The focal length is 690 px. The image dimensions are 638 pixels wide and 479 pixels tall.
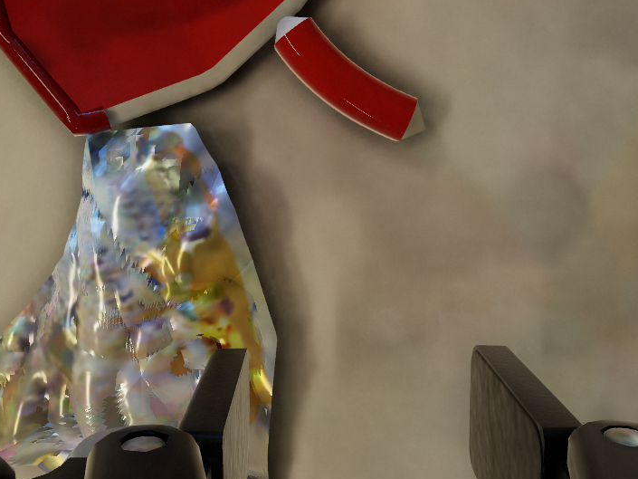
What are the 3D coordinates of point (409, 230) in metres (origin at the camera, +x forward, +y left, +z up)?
(0.149, -0.019, 0.002)

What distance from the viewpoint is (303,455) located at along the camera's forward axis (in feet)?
0.51

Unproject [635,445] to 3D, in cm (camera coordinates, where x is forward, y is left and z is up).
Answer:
(7.4, -3.3, -2.2)

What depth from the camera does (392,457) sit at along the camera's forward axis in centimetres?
15.7

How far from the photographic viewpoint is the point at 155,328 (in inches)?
5.12

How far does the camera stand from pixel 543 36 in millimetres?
143

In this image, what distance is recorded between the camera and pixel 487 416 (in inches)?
4.32

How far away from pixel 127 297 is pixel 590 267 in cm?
9.7

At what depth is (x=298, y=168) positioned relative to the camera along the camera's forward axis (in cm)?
14.7

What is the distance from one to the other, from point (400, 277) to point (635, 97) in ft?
0.20

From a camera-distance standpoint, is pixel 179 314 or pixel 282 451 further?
pixel 282 451

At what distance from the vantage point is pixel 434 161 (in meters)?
0.15

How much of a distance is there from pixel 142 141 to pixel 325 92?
3.6cm

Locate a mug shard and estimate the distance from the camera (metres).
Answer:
[367, 101], 0.130 metres

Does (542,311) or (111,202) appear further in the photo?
(542,311)

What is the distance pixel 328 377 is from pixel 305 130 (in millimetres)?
54

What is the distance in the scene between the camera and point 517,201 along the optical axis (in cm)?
14.8

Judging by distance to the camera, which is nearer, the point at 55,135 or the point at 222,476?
the point at 222,476
